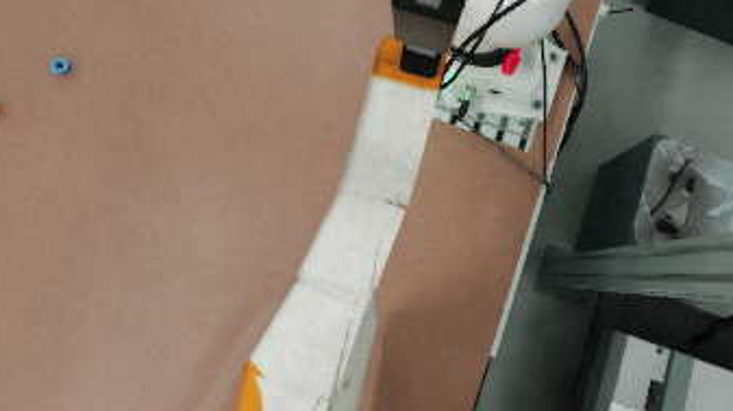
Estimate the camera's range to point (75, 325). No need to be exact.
85 cm
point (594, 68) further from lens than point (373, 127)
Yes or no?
yes
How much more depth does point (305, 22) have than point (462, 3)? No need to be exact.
69 cm
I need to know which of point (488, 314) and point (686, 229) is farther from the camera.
point (686, 229)
